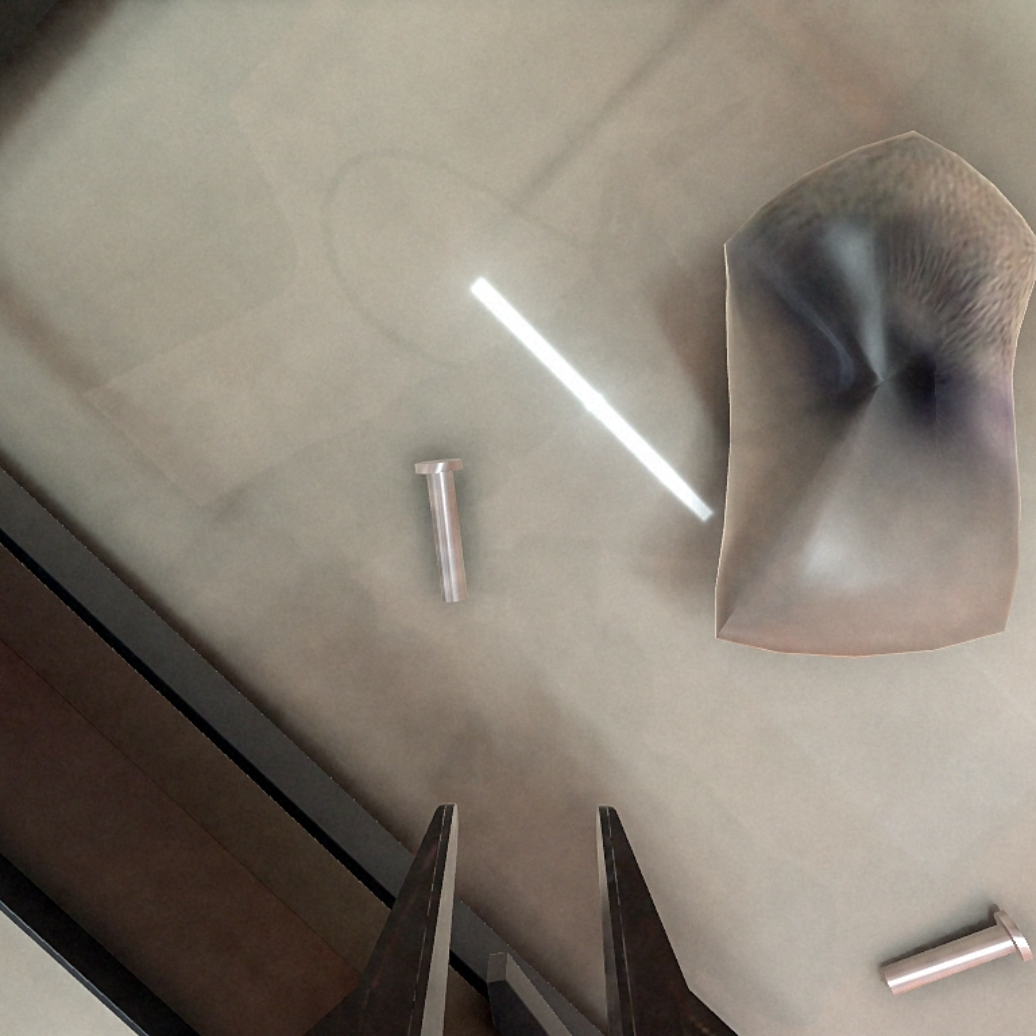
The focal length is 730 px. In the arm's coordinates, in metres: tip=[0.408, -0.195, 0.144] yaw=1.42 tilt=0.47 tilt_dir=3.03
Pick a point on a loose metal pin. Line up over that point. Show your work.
Loose metal pin: at (997, 935)
Going straight down, the gripper lands at: (535, 688)
Error right in the picture ≈ 0.102 m
Error up in the picture ≈ -0.052 m
Picture right, in the arm's axes = (cos(yaw), sin(yaw)) = (cos(1.42), sin(1.42)) = (0.150, 0.989)
Picture up, in the arm's axes = (-sin(yaw), cos(yaw)) = (-0.989, 0.150)
Move = error right × picture right + error up × picture up = 0.102 × (0.150, 0.989) + (-0.052) × (-0.989, 0.150) = (0.067, 0.093) m
Goal = tip + move = (0.408, -0.195) + (0.067, 0.093) = (0.475, -0.102) m
Distance to move = √(0.067² + 0.093²) = 0.115 m
Lined up to begin with (within 0.02 m)? 0.115 ≥ 0.02, so no
